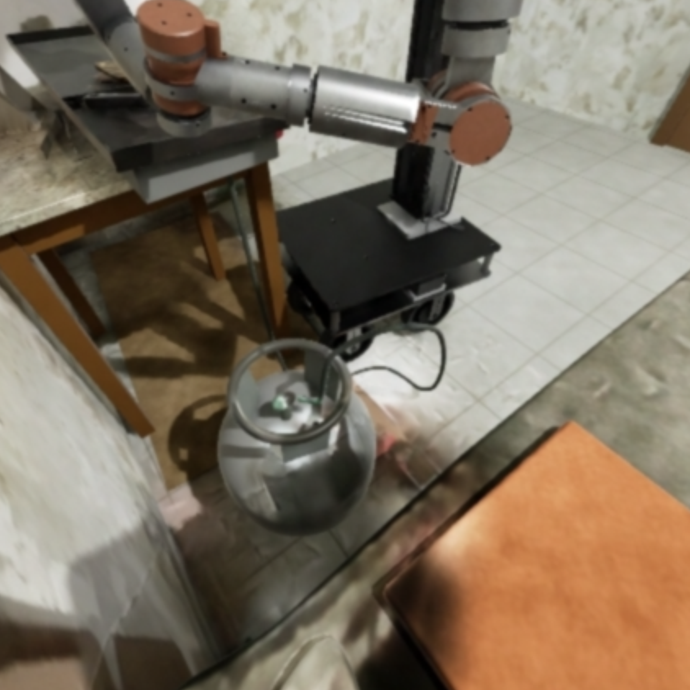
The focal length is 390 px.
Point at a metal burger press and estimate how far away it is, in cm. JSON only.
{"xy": [2, 98], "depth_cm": 77.8}
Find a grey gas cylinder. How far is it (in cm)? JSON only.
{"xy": [331, 455], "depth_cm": 76.2}
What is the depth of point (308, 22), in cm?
177.8
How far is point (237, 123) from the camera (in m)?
0.582
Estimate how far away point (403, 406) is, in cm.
119.2
